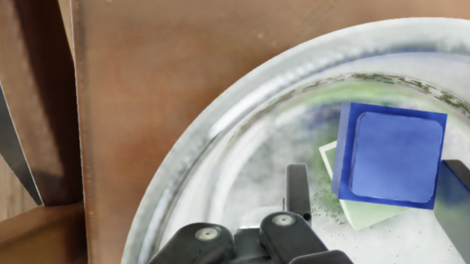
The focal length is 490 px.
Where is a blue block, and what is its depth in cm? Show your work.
Location: (382, 143)
Edge pixels: (335, 149), (440, 162)
Size in the image = √((440 - 335)² + (162 - 149)²) = 106 px
Actual size ≈ 3.5 cm
Distance = focal length × actual size / size in the image = 490 × 3.5 / 106 = 16.2 cm
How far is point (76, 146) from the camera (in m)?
0.25
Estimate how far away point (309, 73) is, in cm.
12.1
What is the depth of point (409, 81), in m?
0.19
